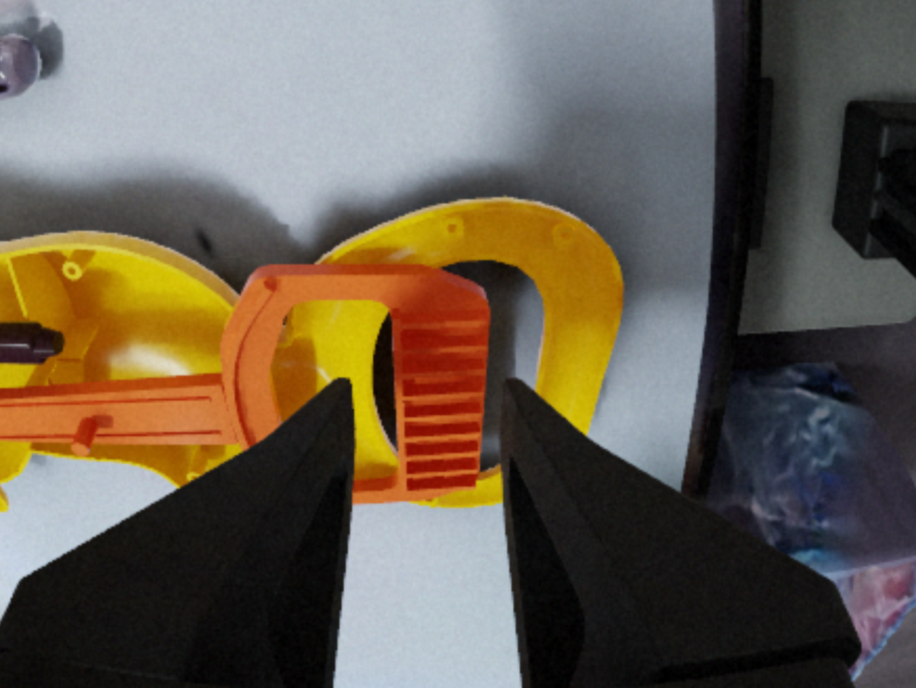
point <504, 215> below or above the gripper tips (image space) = above
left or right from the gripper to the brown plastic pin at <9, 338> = left
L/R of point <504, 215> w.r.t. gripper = right
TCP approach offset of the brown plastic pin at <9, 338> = 1 centimetre
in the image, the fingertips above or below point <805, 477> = above
